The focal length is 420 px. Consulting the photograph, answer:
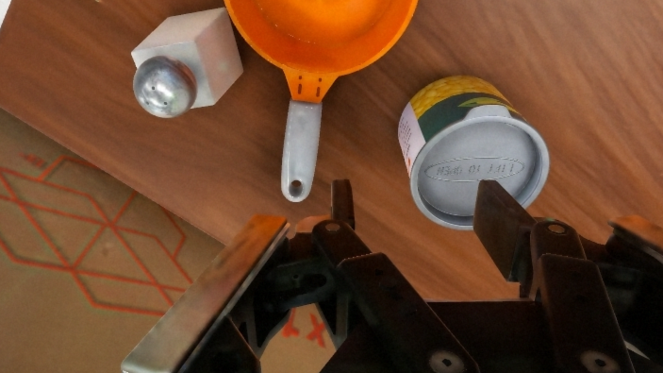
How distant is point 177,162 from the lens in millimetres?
273

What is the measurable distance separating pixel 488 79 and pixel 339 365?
207 millimetres

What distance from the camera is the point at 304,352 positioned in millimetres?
342

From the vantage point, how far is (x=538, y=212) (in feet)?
0.957

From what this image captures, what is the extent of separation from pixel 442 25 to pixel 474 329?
0.595 feet

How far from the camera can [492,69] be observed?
239 mm

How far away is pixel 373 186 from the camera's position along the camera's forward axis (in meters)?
0.281

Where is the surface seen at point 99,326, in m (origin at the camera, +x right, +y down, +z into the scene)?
(-0.140, 0.084, 0.251)

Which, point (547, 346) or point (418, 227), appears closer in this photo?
point (547, 346)

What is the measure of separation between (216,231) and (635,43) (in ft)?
0.913

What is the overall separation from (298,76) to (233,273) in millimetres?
143

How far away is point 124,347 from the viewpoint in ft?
0.832

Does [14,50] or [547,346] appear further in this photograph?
[14,50]

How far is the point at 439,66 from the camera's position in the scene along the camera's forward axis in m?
0.238

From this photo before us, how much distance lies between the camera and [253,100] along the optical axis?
0.819ft

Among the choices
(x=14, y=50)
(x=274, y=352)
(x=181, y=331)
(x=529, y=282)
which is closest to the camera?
(x=181, y=331)

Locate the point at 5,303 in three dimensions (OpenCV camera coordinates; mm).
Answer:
(-178, 64, 225)
